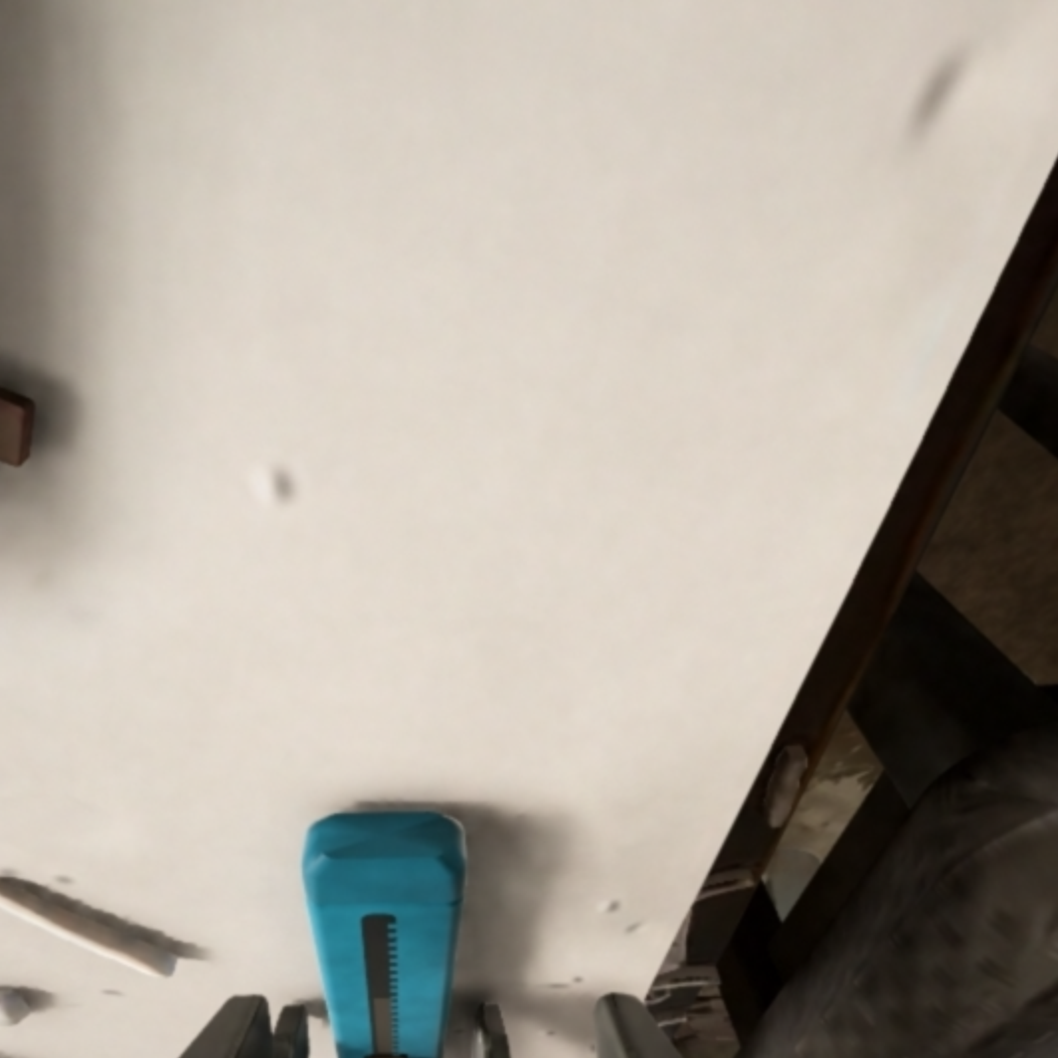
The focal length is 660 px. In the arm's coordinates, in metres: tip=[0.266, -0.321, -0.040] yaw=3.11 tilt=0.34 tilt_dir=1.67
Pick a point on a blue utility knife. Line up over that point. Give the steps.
Blue utility knife: pixel (362, 905)
Spot straight below the gripper: (429, 928)
Offset right in the image ≈ -0.010 m
Offset up in the image ≈ 0.007 m
Image right, in the arm's axes = (cos(yaw), sin(yaw)) = (cos(3.11), sin(3.11)) = (-1.000, 0.032)
Image up, in the arm's axes = (-sin(yaw), cos(yaw)) = (-0.032, -1.000)
Move = offset right × image right + offset up × image up = -0.010 × (-1.000, 0.032) + 0.007 × (-0.032, -1.000) = (0.010, -0.007) m
Target = tip + move = (0.266, -0.321) + (0.010, -0.007) = (0.276, -0.328) m
Distance to move = √(0.010² + (-0.007)²) = 0.012 m
Lined up before moving (within 0.02 m)? 0.012 < 0.02, so yes
